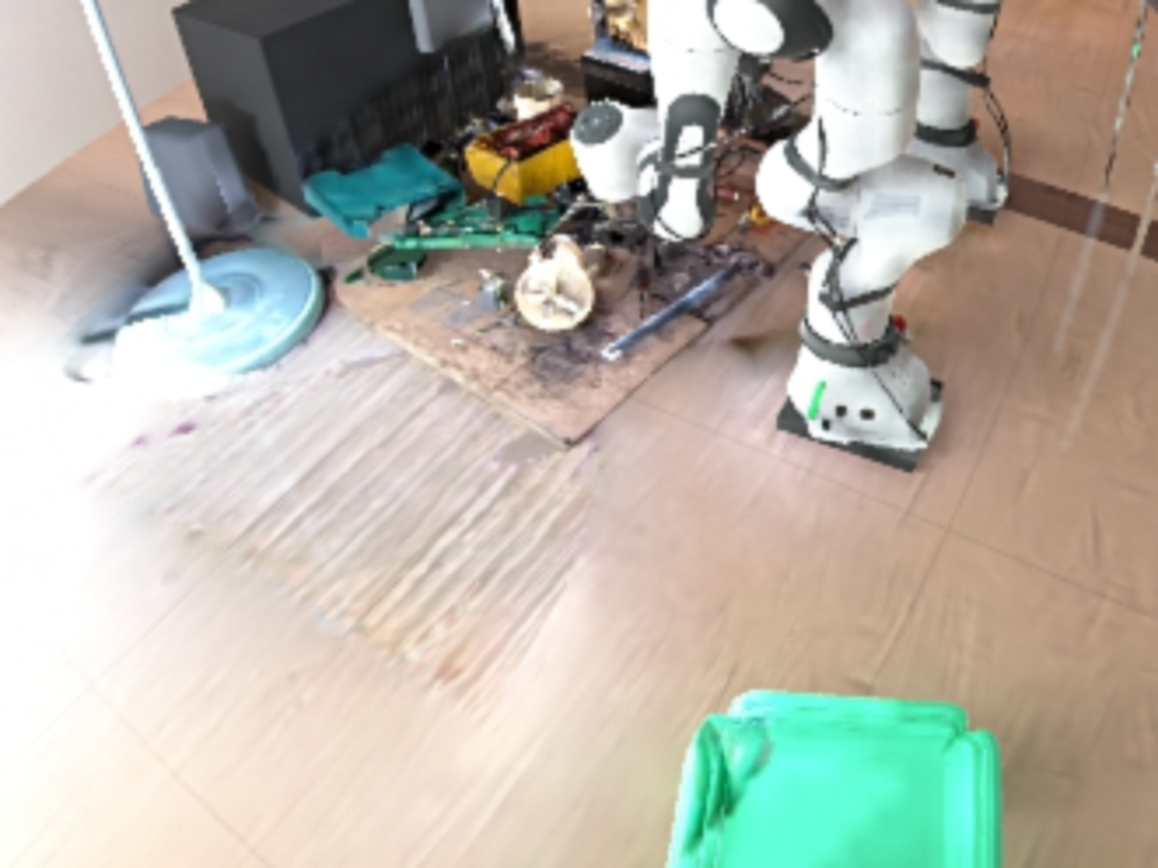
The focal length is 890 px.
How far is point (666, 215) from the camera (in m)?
1.078
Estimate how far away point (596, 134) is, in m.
1.092
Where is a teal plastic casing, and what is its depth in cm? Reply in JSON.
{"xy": [369, 187], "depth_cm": 163.8}
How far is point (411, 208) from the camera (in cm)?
160.1
